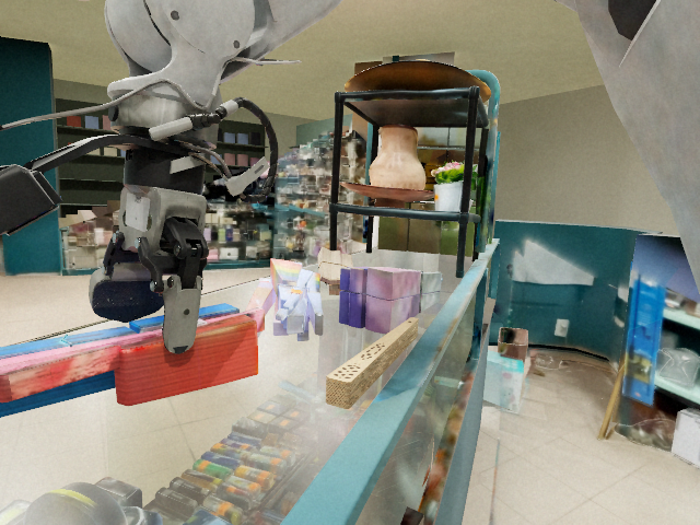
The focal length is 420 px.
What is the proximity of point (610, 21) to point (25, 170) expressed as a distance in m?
0.301

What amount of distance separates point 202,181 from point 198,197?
24mm

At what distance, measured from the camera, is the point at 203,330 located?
34.4 cm

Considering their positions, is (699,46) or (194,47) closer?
(699,46)

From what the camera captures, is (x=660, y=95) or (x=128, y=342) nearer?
(x=660, y=95)

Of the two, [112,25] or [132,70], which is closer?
[112,25]

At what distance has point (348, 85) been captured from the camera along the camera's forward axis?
100.8cm

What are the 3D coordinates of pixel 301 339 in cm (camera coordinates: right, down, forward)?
(-5.4, 8.6, 46.8)

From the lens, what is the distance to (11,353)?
0.909ft

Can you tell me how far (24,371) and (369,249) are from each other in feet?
3.427

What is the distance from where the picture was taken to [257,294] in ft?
1.897

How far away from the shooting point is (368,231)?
49.71 inches

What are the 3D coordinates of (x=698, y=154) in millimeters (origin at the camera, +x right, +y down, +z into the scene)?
(120, -37, 146)

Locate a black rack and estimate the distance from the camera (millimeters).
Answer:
(445, 108), 981 millimeters

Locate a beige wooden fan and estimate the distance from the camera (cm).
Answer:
(371,360), 36.5 cm

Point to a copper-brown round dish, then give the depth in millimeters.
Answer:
(389, 197), 989 millimeters

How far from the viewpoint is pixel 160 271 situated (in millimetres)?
296

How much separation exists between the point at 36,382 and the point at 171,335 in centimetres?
8.3

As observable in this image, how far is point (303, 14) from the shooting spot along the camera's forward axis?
0.341 m

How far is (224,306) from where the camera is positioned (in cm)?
40.8
